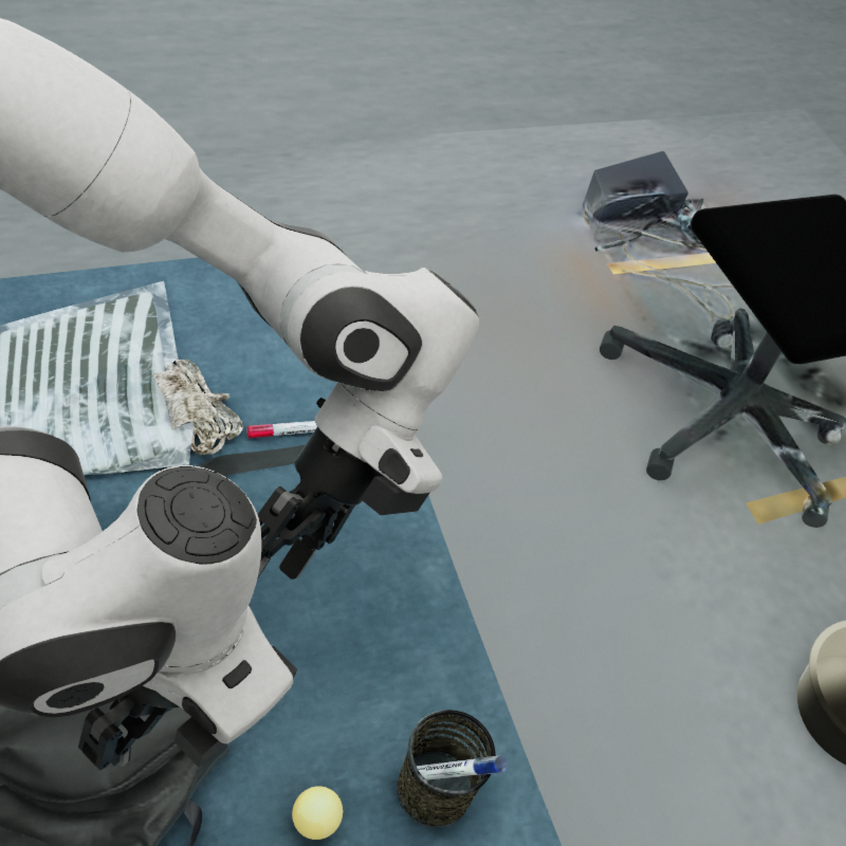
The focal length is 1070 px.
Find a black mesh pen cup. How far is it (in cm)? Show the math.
Location: (423, 805)
Endpoints: (430, 826), (462, 711)
Size in pixels = sqrt((462 - 430)^2 + (826 - 711)^2) = 119 px
Physical size: about 12.7 cm
Distance = focal length * physical size / size in pixels = 1070 * 12.7 / 119 = 114.2 cm
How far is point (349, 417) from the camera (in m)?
0.976
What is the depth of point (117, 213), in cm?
75.8
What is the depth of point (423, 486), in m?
0.981
